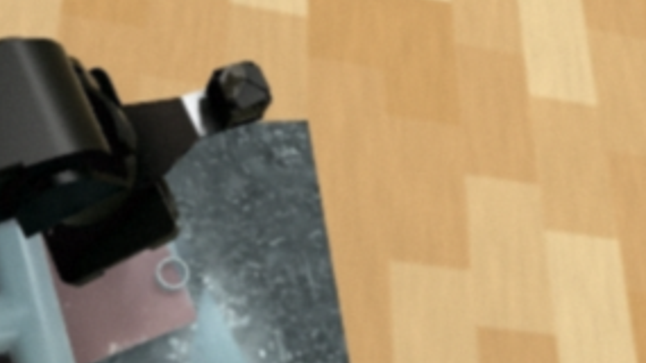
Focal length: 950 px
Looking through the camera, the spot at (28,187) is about 15.2 inches away.
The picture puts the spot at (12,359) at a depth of 21.0 inches.
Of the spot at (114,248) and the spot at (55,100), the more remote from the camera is the spot at (114,248).
